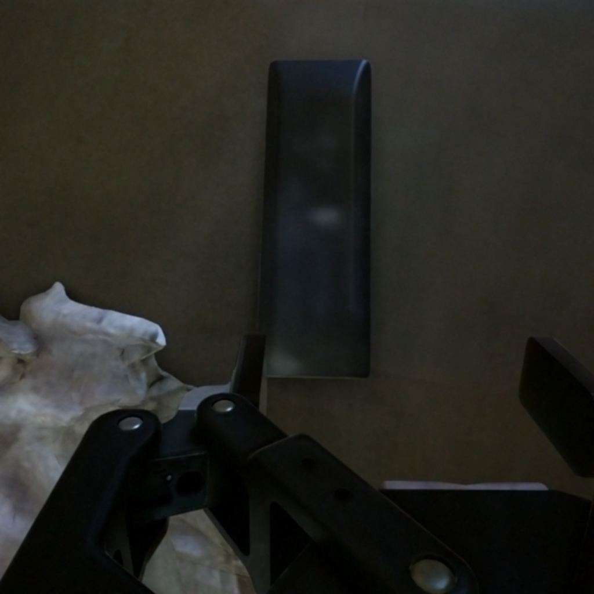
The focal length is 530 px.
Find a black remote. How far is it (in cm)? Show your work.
Pixel: (299, 216)
Edge pixels: (313, 378), (315, 59)
Size in pixels = √((315 - 313)² + (378 - 59)²) = 319 px
True size ≈ 15.6 cm
Distance = focal length · true size / size in pixels = 530 · 15.6 / 319 = 25.9 cm
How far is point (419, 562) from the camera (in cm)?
7.0
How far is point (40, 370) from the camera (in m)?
0.267
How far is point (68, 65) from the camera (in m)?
0.323
